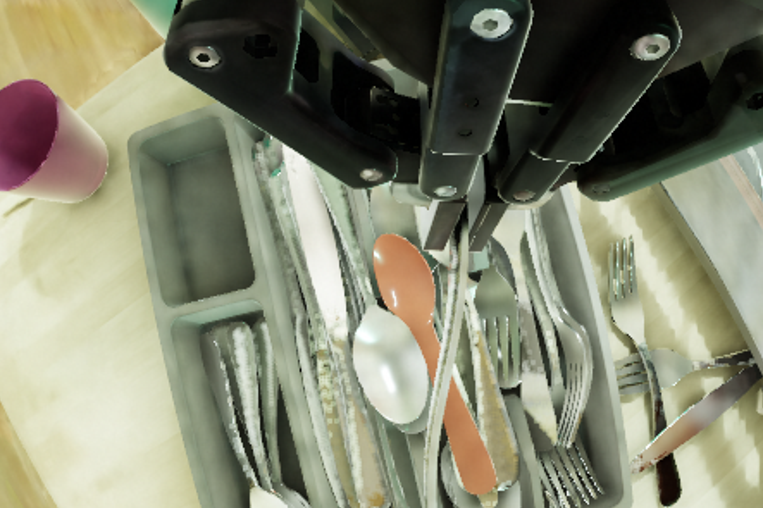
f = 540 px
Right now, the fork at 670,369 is 257 mm from the gripper tips.
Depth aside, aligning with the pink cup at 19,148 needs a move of 266 mm to the left and 129 mm up.
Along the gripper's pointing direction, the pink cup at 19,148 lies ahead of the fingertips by 128 mm.
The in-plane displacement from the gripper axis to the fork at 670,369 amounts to 191 mm to the right and 28 mm down.
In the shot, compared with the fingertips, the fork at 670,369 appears lower.
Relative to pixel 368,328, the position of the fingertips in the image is higher.
